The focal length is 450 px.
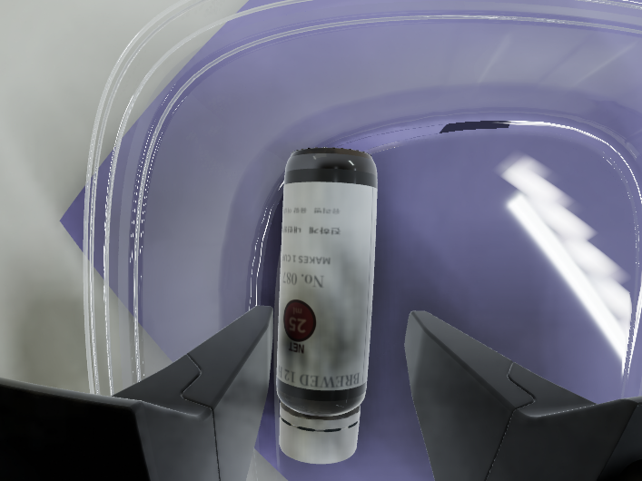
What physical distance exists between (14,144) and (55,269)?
0.183 feet

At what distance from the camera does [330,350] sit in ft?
0.344

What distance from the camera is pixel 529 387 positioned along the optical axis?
2.62 inches

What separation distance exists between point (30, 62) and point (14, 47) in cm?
1.6

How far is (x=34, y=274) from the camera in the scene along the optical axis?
0.149 meters

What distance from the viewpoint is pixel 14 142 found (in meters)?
0.151

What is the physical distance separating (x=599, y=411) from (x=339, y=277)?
7.0cm

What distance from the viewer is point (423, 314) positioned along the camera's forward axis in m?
0.105

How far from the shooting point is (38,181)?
148mm

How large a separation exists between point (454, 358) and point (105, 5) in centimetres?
16.8

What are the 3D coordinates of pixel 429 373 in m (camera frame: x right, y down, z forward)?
(0.023, 0.028, 0.091)

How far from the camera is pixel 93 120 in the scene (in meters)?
0.145

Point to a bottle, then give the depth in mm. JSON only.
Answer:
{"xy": [336, 177], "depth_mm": 105}

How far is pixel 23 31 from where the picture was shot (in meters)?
0.151

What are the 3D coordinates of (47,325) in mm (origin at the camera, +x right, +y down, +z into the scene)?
(-103, 32, 148)
